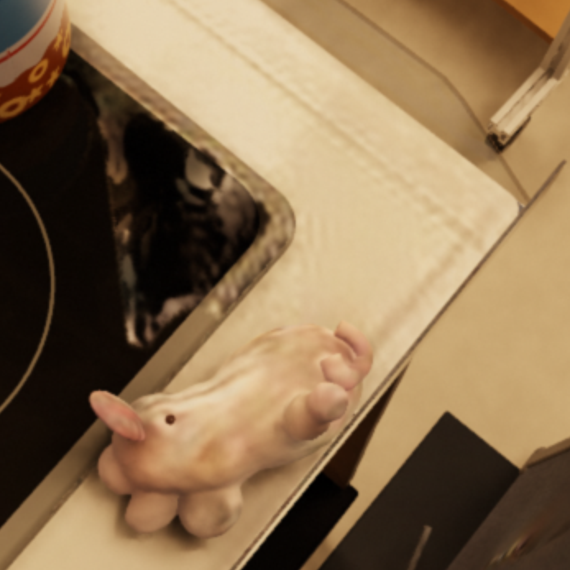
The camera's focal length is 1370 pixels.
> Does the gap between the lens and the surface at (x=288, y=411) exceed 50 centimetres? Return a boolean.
false
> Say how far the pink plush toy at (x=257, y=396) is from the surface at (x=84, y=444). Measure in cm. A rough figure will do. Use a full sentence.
The Euclidean distance from the pink plush toy at (x=257, y=396) to the surface at (x=84, y=444) measures 6 centimetres.
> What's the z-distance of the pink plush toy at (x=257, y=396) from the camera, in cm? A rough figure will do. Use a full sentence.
The depth at the pink plush toy at (x=257, y=396) is 37 centimetres.
